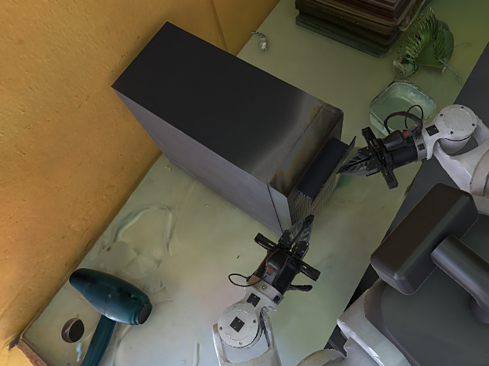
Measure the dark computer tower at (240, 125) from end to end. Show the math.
Real span ≈ 48.9 cm
Edge pixels: (137, 56), (334, 189)
Span in pixels = √((334 − 137)² + (189 − 56)²) = 238 px
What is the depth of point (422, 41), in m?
1.09
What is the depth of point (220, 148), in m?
0.74
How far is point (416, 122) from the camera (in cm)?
80.2
